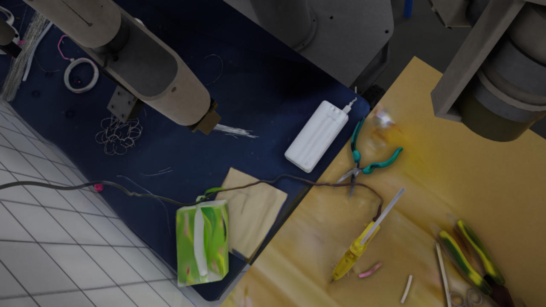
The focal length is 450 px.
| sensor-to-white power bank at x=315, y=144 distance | 95.3 centimeters. |
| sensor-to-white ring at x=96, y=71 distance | 111.8 centimeters. |
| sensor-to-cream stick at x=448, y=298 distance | 85.7 centimeters. |
